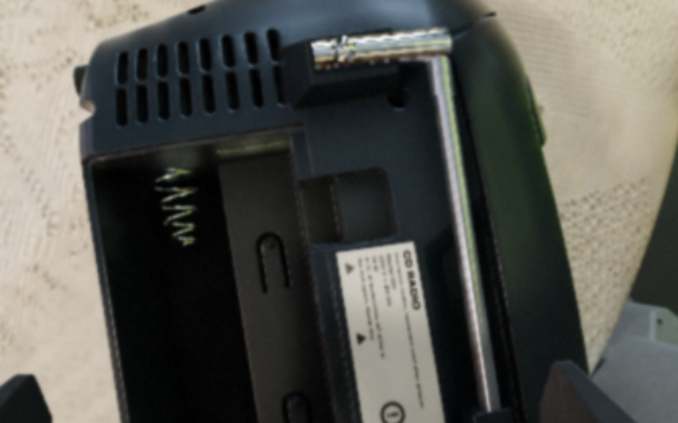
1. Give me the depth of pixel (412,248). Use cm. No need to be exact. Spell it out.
sixteen centimetres
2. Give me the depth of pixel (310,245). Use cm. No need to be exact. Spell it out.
seventeen centimetres
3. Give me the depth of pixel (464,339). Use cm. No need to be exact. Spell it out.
sixteen centimetres
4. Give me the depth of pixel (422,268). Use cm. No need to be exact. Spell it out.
sixteen centimetres
